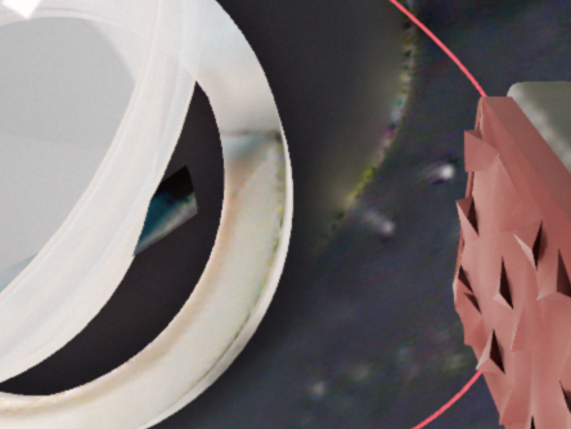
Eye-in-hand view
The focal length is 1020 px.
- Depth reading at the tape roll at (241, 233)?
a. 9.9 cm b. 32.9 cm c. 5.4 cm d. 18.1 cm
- d
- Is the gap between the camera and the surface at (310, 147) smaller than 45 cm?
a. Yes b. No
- a
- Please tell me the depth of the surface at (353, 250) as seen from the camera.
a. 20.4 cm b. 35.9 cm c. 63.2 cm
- a
